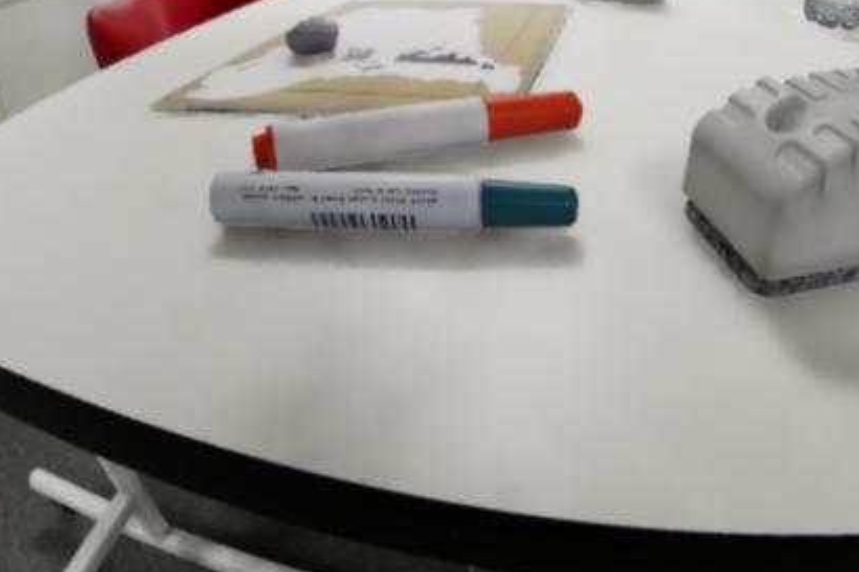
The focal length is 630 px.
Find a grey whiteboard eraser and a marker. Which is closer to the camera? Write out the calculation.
Grey whiteboard eraser: at (780, 162), depth ~ 16.0 cm
Marker: at (313, 198), depth ~ 19.4 cm
Comparison: 16.0 < 19.4
Closer to the camera: grey whiteboard eraser
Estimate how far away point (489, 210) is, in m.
0.192
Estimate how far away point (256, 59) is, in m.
0.391
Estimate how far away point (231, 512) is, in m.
0.864
